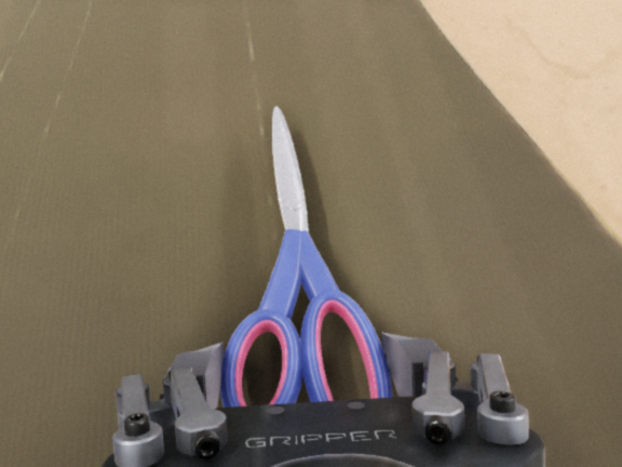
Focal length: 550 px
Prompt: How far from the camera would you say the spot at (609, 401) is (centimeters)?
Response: 23.7cm

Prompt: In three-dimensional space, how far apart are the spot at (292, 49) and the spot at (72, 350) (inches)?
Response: 8.8in

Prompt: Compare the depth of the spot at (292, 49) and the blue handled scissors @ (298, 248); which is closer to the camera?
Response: the blue handled scissors @ (298, 248)

